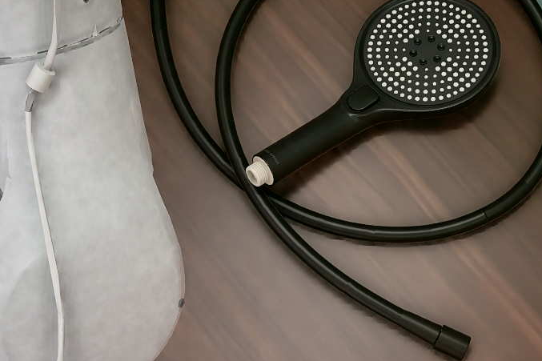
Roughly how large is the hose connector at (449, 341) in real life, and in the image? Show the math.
Actual size ~ 2.5 cm
Edges: (438, 337), (466, 349)
Size in pixels = sqrt((466 - 438)**2 + (349 - 337)**2) = 30 px
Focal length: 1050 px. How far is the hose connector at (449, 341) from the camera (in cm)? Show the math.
Distance from the camera = focal length * actual size / size in pixels = 1050 * 2.5 / 30 = 87.5 cm
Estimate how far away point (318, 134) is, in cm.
89.3
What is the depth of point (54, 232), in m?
0.458
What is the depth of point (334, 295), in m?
0.895
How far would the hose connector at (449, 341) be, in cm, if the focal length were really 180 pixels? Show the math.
Distance from the camera = focal length * actual size / size in pixels = 180 * 2.5 / 30 = 15.0 cm
